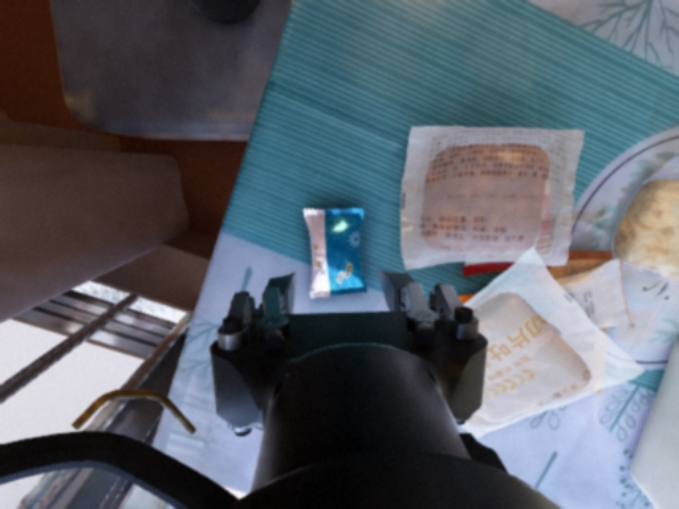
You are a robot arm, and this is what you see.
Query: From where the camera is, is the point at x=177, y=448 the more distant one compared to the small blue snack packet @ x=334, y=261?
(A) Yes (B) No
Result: (A) Yes
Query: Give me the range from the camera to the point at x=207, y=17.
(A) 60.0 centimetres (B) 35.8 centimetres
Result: (A) 60.0 centimetres
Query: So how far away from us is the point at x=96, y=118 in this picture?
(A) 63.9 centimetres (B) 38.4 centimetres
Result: (A) 63.9 centimetres
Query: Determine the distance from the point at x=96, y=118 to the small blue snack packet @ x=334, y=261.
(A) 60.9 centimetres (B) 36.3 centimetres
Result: (A) 60.9 centimetres
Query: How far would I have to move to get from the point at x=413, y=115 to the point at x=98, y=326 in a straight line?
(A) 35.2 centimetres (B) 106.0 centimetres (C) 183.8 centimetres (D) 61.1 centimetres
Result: (D) 61.1 centimetres
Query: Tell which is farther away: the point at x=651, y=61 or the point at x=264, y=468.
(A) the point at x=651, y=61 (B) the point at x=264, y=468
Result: (A) the point at x=651, y=61
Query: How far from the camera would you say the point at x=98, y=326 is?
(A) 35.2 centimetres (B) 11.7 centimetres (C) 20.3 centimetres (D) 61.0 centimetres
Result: (D) 61.0 centimetres
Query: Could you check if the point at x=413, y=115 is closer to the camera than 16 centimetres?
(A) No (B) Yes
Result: (A) No
